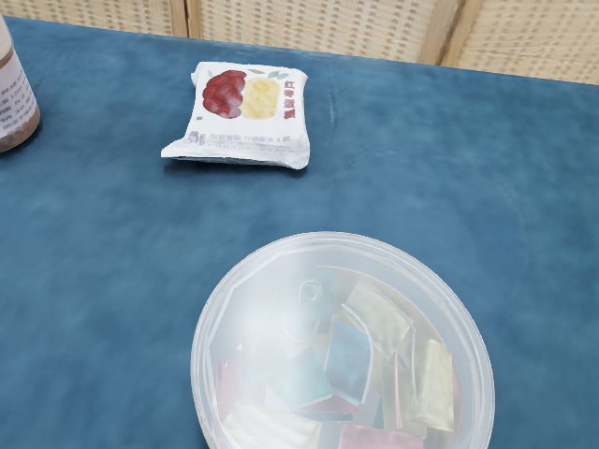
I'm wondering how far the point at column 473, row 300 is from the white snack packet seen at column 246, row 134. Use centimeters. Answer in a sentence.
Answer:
In the real scene, the white snack packet seen at column 246, row 134 and the point at column 473, row 300 are separated by 17.3 cm, point to point.
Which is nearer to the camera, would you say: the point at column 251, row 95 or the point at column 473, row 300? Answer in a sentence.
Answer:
Between the point at column 473, row 300 and the point at column 251, row 95, the nearer to the camera turns out to be the point at column 473, row 300.
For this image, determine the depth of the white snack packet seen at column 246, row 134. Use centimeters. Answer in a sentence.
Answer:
The camera sees the white snack packet seen at column 246, row 134 at a depth of 27.7 cm.
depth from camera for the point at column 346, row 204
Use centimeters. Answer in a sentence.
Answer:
The distance between the lens and the point at column 346, row 204 is 27.3 cm.
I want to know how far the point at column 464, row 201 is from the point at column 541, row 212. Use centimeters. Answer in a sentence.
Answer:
The estimated distance from the point at column 541, row 212 to the point at column 464, row 201 is 5.4 cm.
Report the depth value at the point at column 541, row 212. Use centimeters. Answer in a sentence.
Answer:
The distance from the camera to the point at column 541, row 212 is 29.0 cm.
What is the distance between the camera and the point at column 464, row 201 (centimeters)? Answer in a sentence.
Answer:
Seen from the camera, the point at column 464, row 201 lies at a depth of 28.8 cm.
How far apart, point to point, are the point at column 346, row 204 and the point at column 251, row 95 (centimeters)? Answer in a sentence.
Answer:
The actual distance between the point at column 346, row 204 and the point at column 251, row 95 is close to 10.3 cm.
